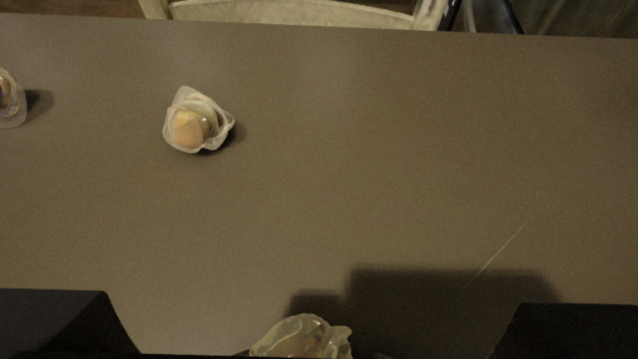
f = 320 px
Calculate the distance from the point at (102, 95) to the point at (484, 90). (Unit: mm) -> Approx. 300 mm
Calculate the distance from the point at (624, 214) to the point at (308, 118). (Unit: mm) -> Approx. 206 mm
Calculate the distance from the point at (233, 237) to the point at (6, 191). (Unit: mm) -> Approx. 149 mm
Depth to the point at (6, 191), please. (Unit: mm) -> Approx. 200 mm
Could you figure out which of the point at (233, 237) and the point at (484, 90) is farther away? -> The point at (484, 90)
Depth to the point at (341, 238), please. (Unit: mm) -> Approx. 183 mm
